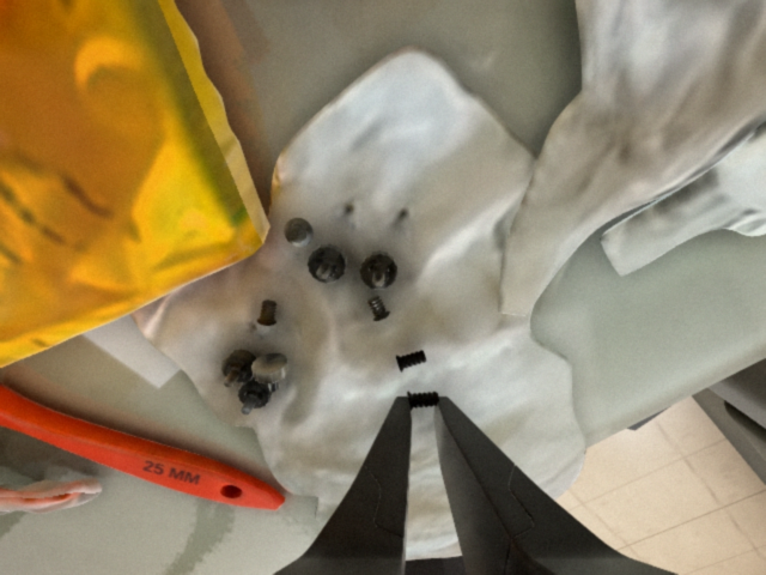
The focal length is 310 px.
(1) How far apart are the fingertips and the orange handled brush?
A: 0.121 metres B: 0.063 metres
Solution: A: 0.121 metres
